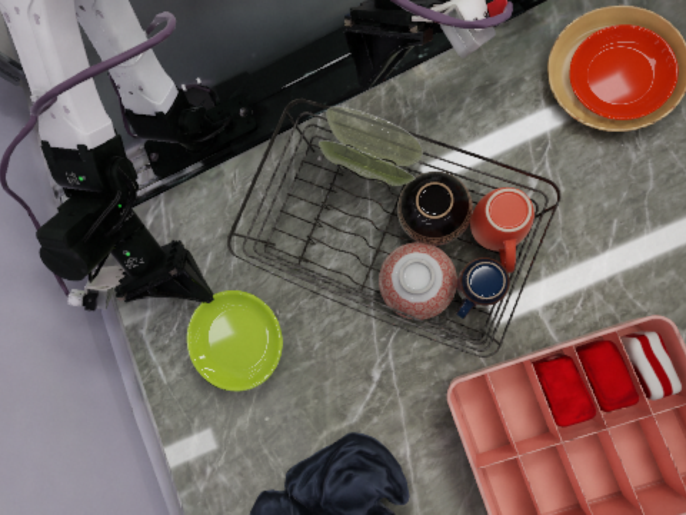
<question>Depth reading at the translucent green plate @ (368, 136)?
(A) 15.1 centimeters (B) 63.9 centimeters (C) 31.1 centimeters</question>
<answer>(B)</answer>
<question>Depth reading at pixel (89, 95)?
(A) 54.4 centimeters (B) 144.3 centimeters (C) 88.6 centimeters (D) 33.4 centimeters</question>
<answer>(A)</answer>
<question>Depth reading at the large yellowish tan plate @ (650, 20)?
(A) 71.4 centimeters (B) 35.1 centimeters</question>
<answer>(A)</answer>
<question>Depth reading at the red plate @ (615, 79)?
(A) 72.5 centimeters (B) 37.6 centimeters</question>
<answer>(A)</answer>
